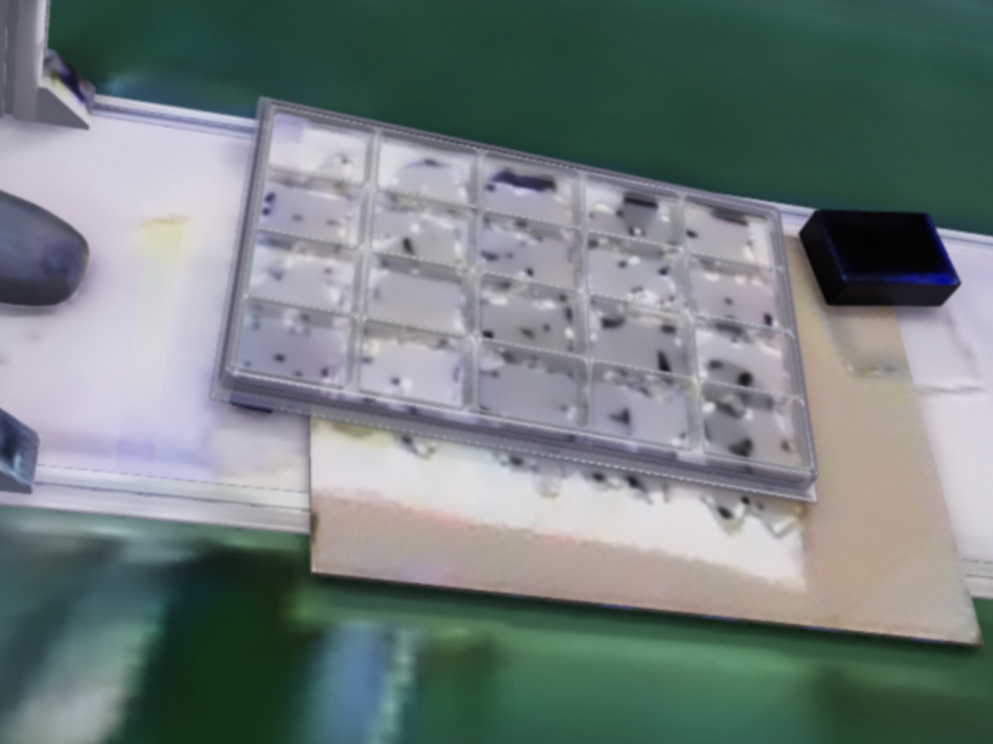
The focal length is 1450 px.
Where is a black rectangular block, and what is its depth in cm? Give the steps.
Position in the image: (896, 247)
Edges: (808, 258), (950, 258)
Apparent span = 950 - 808 = 142 px
Physical span ≈ 13.0 cm
Distance = focal length · physical span / apparent span = 1450 · 13.0 / 142 = 132.7 cm
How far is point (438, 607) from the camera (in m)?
1.016
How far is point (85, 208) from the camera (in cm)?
114.0
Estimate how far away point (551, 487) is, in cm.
108.7
